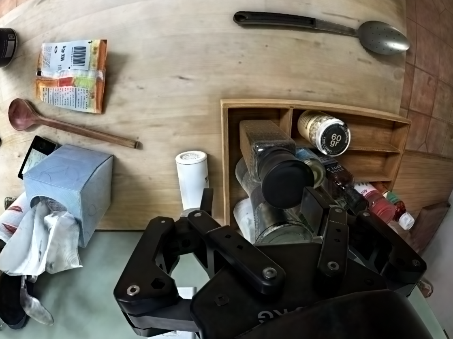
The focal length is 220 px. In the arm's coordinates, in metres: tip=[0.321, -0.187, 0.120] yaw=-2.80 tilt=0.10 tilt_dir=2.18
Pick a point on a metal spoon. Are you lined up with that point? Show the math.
Metal spoon: pixel (384, 35)
Spot straight below the gripper: (232, 129)
Error right in the picture ≈ 0.271 m
Error up in the picture ≈ 0.205 m
Picture right, in the arm's axes = (cos(yaw), sin(yaw)) = (cos(-2.80), sin(-2.80)) = (-0.942, -0.335)
Picture up, in the arm's axes = (-sin(yaw), cos(yaw)) = (0.335, -0.942)
Move = error right * picture right + error up * picture up = 0.271 * (-0.942, -0.335) + 0.205 * (0.335, -0.942) = (-0.187, -0.284) m
New position = tip + move = (0.321, -0.187) + (-0.187, -0.284) = (0.134, -0.471) m
Length of the move = sqrt((-0.187)^2 + (-0.284)^2) = 0.340 m
Lined up (within 0.02 m)? 0.340 >= 0.02, so no
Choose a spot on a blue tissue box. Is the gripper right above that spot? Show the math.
Blue tissue box: pixel (83, 194)
Spot straight below the gripper: (232, 129)
Error right in the picture ≈ -0.217 m
Error up in the picture ≈ -0.047 m
Picture right, in the arm's axes = (cos(yaw), sin(yaw)) = (cos(-2.80), sin(-2.80)) = (-0.942, -0.335)
Picture up, in the arm's axes = (-sin(yaw), cos(yaw)) = (0.335, -0.942)
Move = error right * picture right + error up * picture up = -0.217 * (-0.942, -0.335) + (-0.047) * (0.335, -0.942) = (0.189, 0.117) m
New position = tip + move = (0.321, -0.187) + (0.189, 0.117) = (0.510, -0.070) m
Length of the move = sqrt(0.189^2 + 0.117^2) = 0.222 m
Lined up (within 0.02 m)? 0.222 >= 0.02, so no
